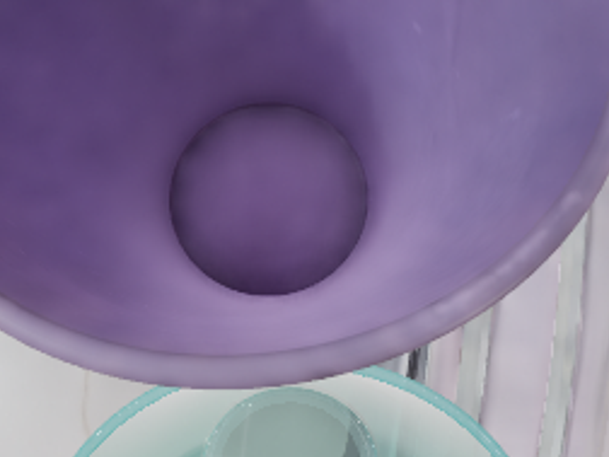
Which one's further back, the spot at x=528, y=105 or the spot at x=298, y=170?
Answer: The spot at x=298, y=170
In the actual world, the spot at x=486, y=146 is how far from the spot at x=598, y=378? A rough figure will do. Don't use digits.
Answer: Five inches
Is the spot at x=291, y=49 more than 4.1 inches from where the picture was taken?
Answer: Yes
